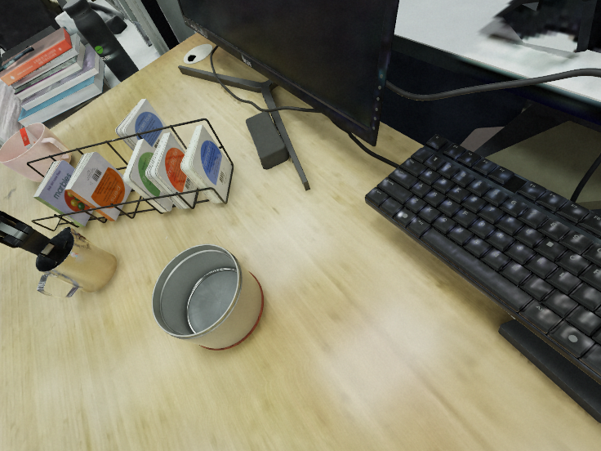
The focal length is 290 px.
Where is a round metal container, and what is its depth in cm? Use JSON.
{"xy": [195, 309], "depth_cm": 39.9}
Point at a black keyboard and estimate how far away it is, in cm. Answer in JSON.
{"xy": [568, 296], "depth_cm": 24.9}
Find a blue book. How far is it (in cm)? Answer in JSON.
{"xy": [51, 112], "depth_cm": 92.5}
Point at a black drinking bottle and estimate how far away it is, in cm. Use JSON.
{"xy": [82, 19], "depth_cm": 84.4}
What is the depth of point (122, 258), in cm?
51.7
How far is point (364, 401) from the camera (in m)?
0.310
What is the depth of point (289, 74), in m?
0.482
